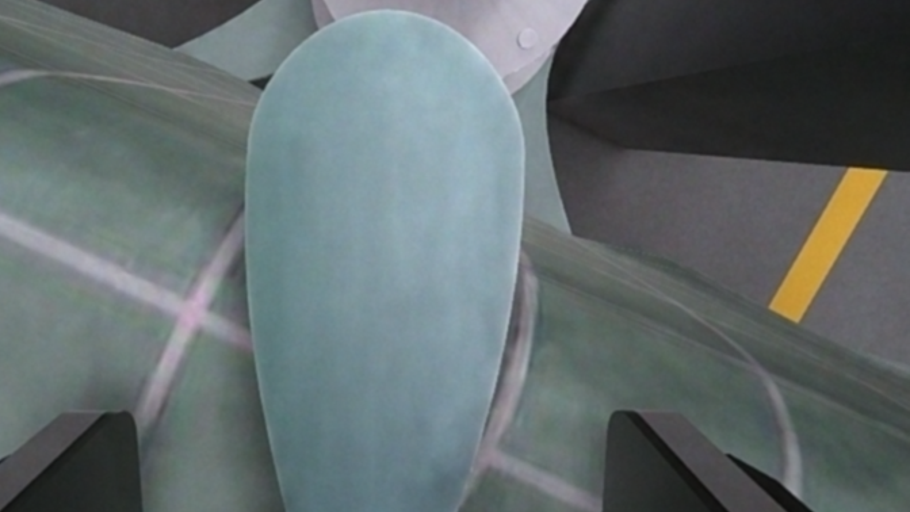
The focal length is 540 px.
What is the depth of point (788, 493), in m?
0.056
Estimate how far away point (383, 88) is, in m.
0.047
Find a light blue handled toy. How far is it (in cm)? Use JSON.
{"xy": [382, 151], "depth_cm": 4.6}
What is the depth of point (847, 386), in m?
0.118
